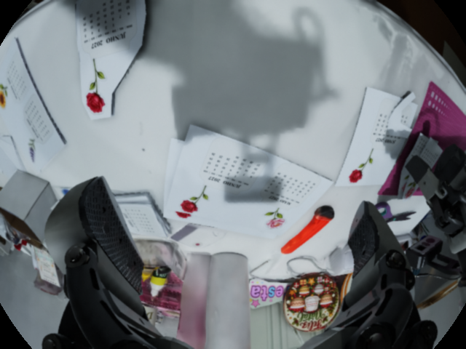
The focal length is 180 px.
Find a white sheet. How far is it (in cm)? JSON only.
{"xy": [218, 182], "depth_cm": 23.9}
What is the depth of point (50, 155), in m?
0.196
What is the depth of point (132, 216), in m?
0.274
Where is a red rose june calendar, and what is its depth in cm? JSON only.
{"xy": [373, 133], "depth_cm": 18.8}
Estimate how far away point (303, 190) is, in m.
0.249
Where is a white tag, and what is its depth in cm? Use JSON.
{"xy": [204, 236], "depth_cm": 33.1}
